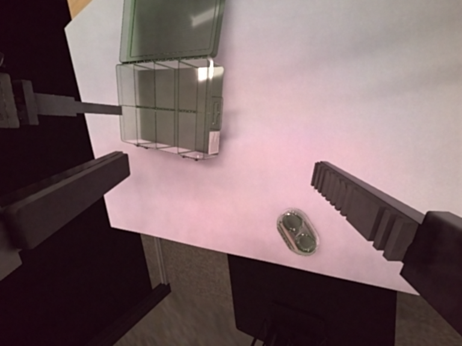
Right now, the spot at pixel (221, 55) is 23.5 centimeters from the gripper tips.
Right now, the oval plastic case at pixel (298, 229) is 18.4 centimeters from the gripper tips.
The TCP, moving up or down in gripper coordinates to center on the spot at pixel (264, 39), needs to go 10.3 centimeters up.
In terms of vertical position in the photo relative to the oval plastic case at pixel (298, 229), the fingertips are further up.
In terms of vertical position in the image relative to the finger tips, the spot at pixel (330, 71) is further up.
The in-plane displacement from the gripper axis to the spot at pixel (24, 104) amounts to 17.5 centimeters left and 3.0 centimeters up.
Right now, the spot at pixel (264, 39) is 21.6 centimeters from the gripper tips.
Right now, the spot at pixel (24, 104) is 20.0 centimeters from the gripper tips.
